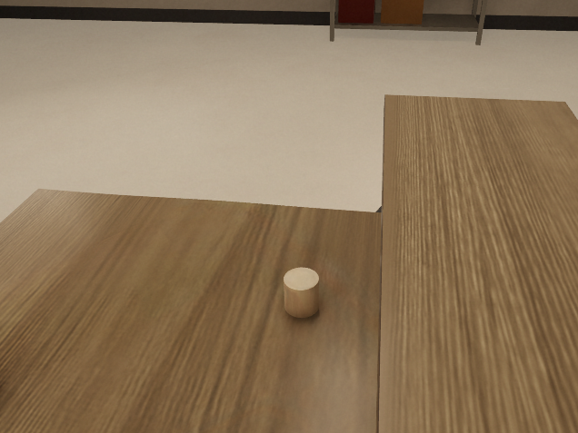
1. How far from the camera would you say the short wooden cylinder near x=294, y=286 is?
42 cm
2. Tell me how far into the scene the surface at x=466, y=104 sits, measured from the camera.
47 cm
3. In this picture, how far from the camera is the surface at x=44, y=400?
38 cm
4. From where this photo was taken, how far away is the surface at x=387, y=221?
32 cm
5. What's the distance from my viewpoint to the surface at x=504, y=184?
35 cm
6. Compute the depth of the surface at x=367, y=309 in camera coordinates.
44 cm
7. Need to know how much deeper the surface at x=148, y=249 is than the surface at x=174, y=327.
9 cm
